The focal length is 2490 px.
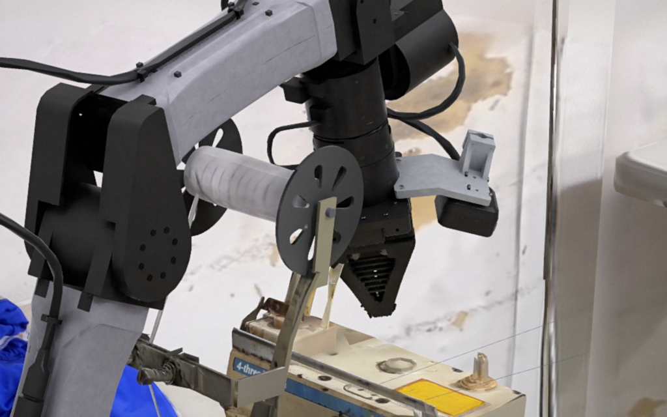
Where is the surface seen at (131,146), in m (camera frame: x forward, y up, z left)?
(1.545, 0.038, 0.125)

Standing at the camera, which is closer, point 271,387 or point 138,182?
point 138,182

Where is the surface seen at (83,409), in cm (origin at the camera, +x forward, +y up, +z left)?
(158.8, -12.8, 15.9)

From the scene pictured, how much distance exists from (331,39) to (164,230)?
0.200m

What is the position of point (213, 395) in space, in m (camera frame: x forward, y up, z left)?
(1.667, -0.125, 0.080)

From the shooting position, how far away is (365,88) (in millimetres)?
1742

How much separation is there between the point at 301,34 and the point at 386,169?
0.152 m

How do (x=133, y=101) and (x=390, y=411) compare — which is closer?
(x=133, y=101)

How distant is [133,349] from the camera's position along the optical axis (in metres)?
1.709

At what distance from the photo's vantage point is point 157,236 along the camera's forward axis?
5.170 ft

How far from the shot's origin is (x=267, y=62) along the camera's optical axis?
1654 mm

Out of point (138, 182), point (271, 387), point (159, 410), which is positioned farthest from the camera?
point (159, 410)

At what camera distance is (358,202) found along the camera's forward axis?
1.706 metres

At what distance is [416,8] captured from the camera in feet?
5.848

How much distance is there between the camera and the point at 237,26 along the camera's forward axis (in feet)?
5.398

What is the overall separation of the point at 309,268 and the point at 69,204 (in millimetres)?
180

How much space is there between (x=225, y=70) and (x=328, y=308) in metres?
0.249

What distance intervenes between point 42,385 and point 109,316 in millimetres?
61

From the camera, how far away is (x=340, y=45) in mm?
1699

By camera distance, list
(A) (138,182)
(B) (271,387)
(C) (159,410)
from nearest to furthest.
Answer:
1. (A) (138,182)
2. (B) (271,387)
3. (C) (159,410)

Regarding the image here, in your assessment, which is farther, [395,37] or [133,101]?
[395,37]

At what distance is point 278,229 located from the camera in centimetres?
164.3

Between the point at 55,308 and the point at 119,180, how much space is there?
93mm
